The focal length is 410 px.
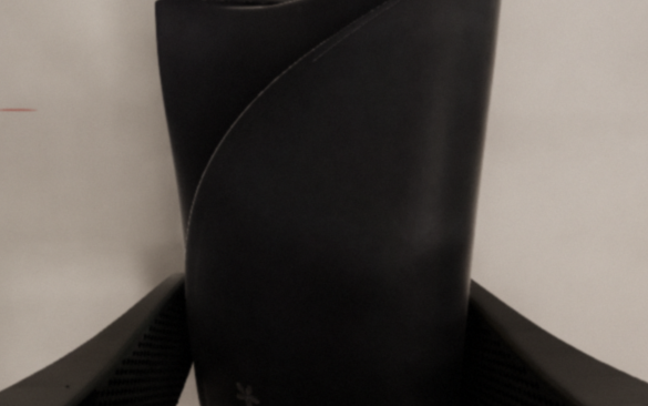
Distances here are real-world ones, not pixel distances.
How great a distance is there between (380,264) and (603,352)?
0.148 m

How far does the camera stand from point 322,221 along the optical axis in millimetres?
73

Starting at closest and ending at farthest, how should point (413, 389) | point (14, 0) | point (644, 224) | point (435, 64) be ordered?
point (435, 64) → point (413, 389) → point (14, 0) → point (644, 224)

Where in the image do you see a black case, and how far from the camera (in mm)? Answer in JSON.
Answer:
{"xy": [331, 159], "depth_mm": 70}

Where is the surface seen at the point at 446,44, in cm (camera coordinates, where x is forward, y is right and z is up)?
(6.2, 1.9, 2.4)

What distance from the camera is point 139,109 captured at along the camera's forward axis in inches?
5.33

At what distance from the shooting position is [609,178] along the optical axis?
5.92 inches

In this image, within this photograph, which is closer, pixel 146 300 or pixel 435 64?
pixel 435 64

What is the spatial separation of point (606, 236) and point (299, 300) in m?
0.134

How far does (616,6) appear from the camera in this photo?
13.3 cm

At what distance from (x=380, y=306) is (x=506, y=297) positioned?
0.105m

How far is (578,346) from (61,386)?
179mm

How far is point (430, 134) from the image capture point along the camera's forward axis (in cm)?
6.7

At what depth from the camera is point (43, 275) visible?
0.500ft

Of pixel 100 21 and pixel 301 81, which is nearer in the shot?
pixel 301 81

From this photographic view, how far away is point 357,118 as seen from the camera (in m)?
0.067

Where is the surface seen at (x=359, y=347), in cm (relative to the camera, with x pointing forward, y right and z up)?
(8.1, 0.7, -2.7)

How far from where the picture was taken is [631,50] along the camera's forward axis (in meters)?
0.137
